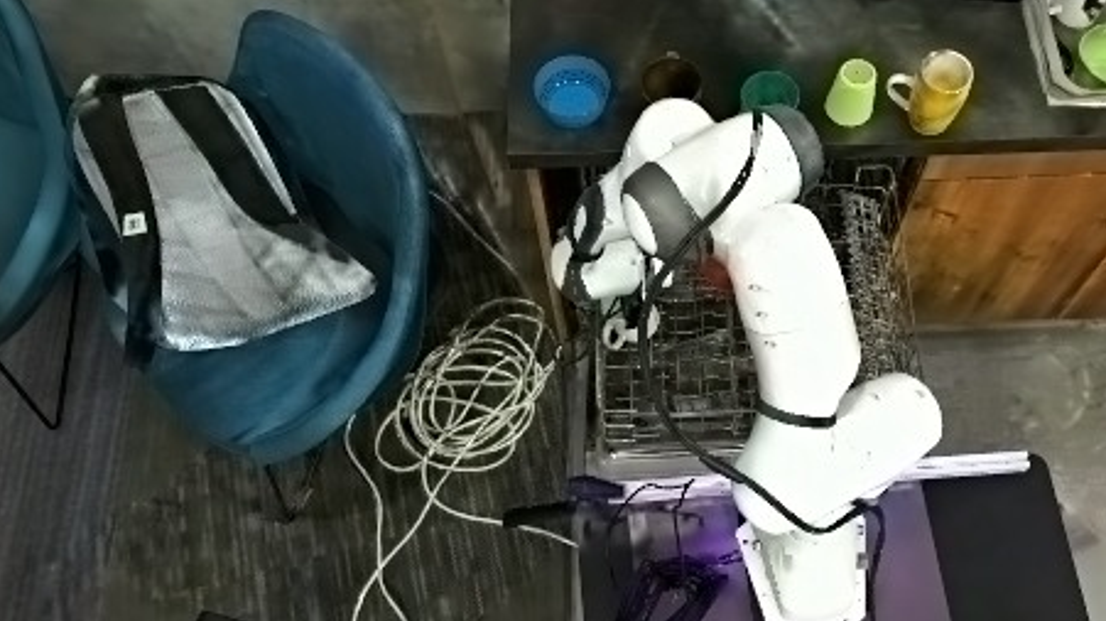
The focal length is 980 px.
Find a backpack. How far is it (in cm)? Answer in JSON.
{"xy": [251, 244], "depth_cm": 186.0}
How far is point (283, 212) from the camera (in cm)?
185.1
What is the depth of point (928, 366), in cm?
236.6
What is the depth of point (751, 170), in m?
0.95
